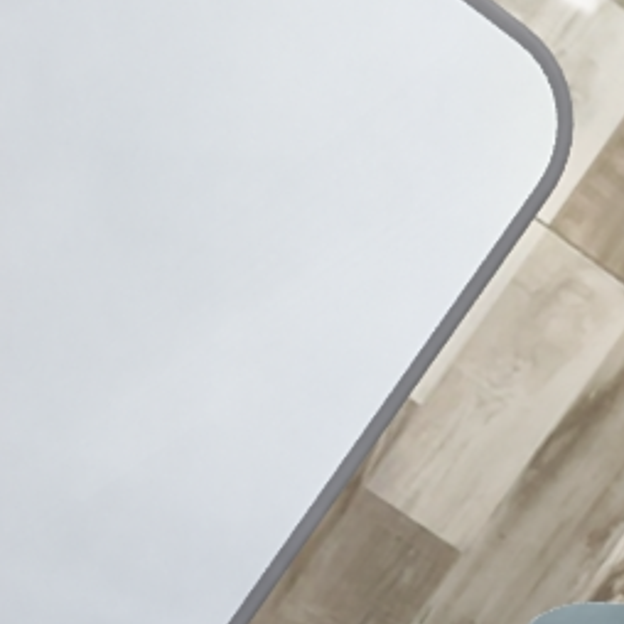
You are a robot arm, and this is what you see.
depth of pixel (143, 492)
(A) 0.220 m
(B) 0.101 m
(A)
depth of pixel (509, 67)
(A) 0.435 m
(B) 0.120 m
(C) 0.229 m
(C)
depth of pixel (249, 269)
(A) 0.221 m
(B) 0.072 m
(C) 0.126 m
(A)
depth of pixel (190, 180)
(A) 0.061 m
(B) 0.217 m
(C) 0.116 m
(B)
depth of pixel (310, 11)
(A) 0.220 m
(B) 0.144 m
(A)
